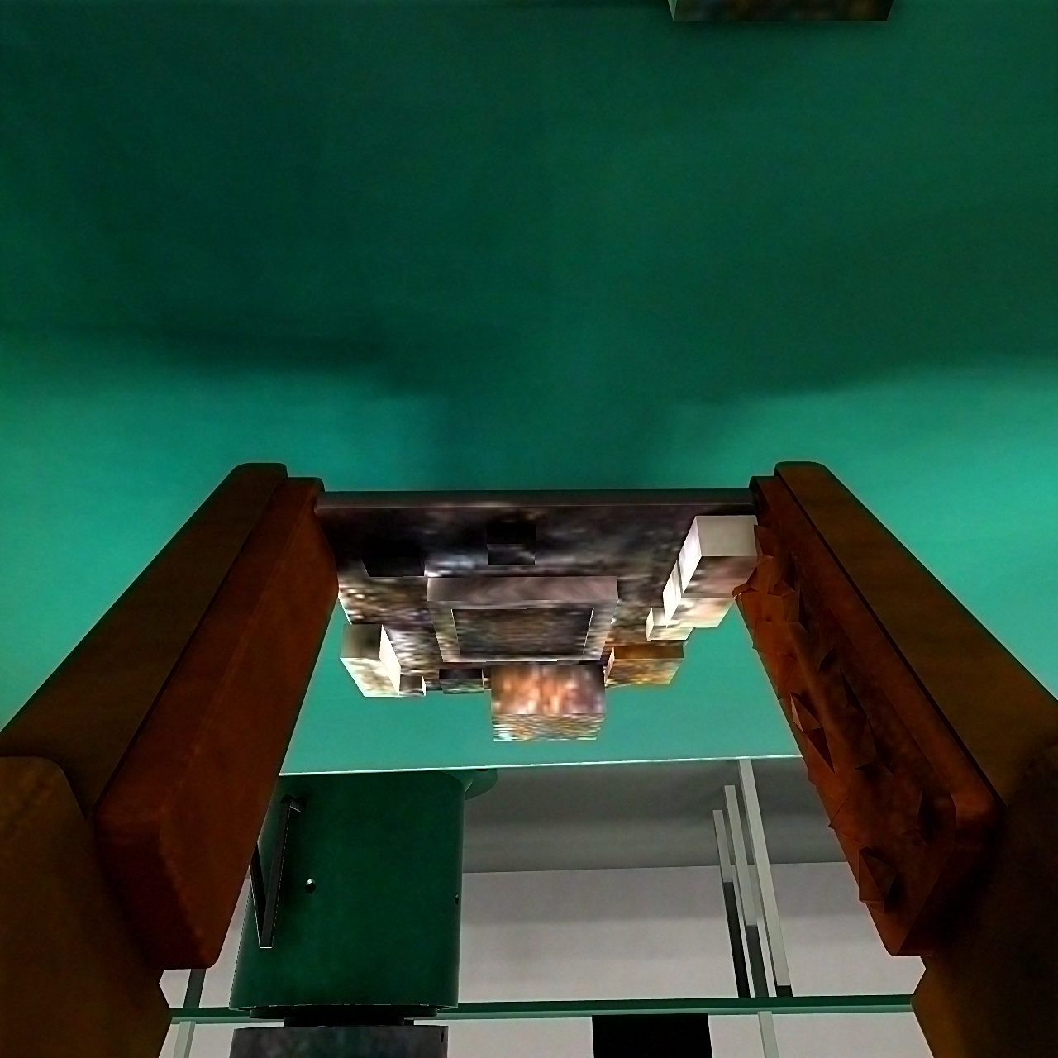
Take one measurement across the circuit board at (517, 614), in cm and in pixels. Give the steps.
Real size ~ 3.9 cm
Opposite edges: (346, 616), (725, 613)
Apparent size = sqrt((725 - 346)**2 + (616 - 613)**2) = 379 px
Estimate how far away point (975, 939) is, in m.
0.04
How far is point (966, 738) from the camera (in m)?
0.04
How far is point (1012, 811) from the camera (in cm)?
3.4
